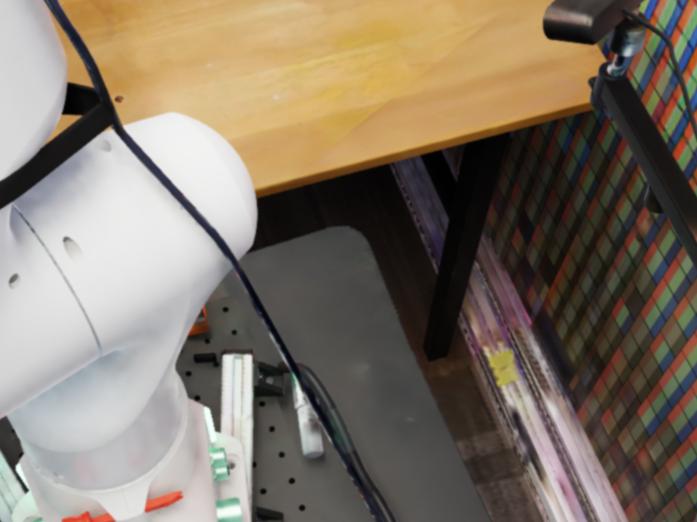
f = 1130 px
Looking at pixel 4,362 and pixel 541,328, the camera sits closer to pixel 4,362.
Looking at pixel 32,19 and pixel 526,120, the camera sits closer to pixel 32,19.
Looking at pixel 470,20 and pixel 533,376, the camera sits closer to pixel 470,20.
Pixel 389,128 and pixel 526,120 are 14.9 cm apart.
Seen from the camera, pixel 389,128 lies at a depth of 118.0 cm.
Between pixel 541,328 and pixel 32,19, the distance is 132.3 cm.
